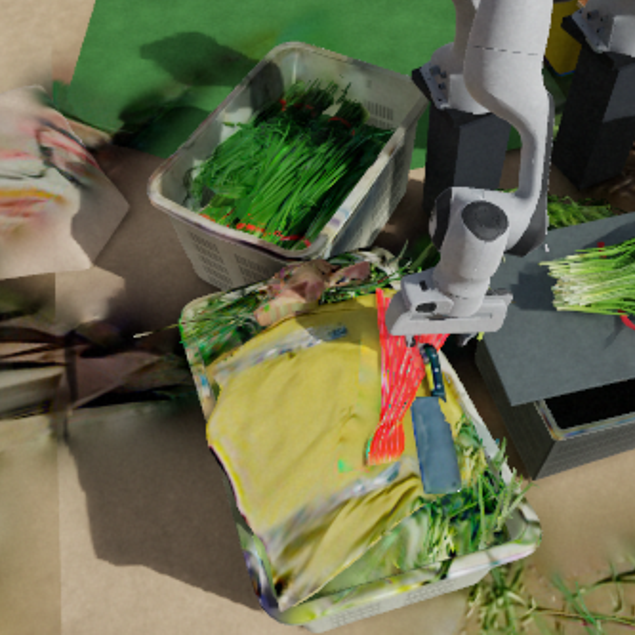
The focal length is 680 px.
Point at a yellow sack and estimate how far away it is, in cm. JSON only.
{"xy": [267, 431], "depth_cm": 117.0}
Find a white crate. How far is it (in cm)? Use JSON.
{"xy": [477, 563], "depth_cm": 105.0}
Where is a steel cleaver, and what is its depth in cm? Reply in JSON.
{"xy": [443, 468], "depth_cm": 113.1}
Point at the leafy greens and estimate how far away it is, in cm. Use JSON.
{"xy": [470, 510], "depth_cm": 110.0}
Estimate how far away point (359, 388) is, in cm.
119.8
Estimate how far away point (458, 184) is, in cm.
170.4
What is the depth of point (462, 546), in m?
1.08
